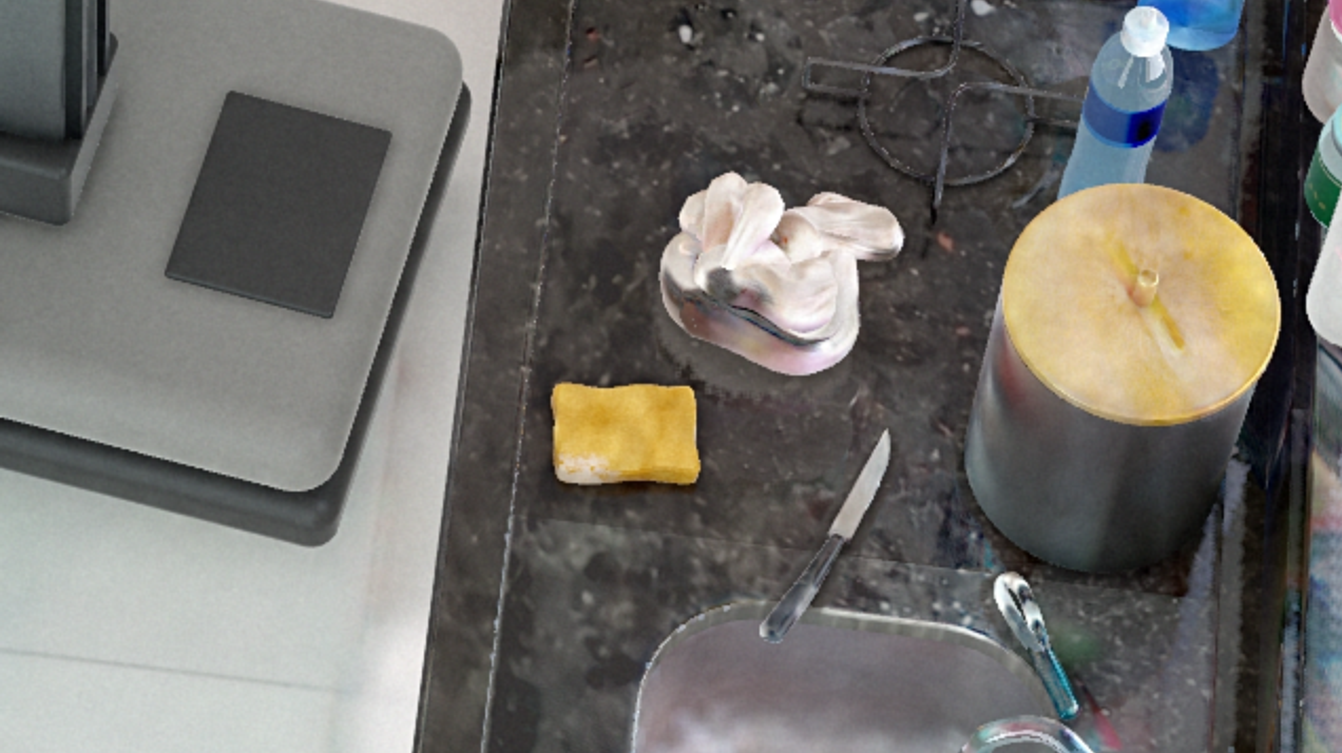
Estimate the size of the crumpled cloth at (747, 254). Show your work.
Real size ≈ 13.8 cm
Edge pixels: (681, 227), (858, 301)
Apparent size = √((858 - 681)² + (301 - 227)²) = 192 px
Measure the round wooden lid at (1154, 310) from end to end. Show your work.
Real size ≈ 19.2 cm
Edge pixels: (1017, 242), (1265, 366)
Apparent size = √((1265 - 1017)² + (366 - 242)²) = 277 px
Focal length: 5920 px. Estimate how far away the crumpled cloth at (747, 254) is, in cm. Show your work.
Distance = focal length · real size / apparent size = 5920 · 13.8 / 192 = 425.5 cm
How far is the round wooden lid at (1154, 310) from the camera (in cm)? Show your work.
Distance = focal length · real size / apparent size = 5920 · 19.2 / 277 = 410.3 cm
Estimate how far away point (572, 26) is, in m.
4.395
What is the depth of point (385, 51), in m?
5.200
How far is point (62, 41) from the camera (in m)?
4.885
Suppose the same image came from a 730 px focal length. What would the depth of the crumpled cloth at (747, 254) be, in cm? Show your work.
Distance = focal length · real size / apparent size = 730 · 13.8 / 192 = 52.5 cm
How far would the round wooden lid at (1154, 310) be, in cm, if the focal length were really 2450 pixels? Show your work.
Distance = focal length · real size / apparent size = 2450 · 19.2 / 277 = 169.8 cm
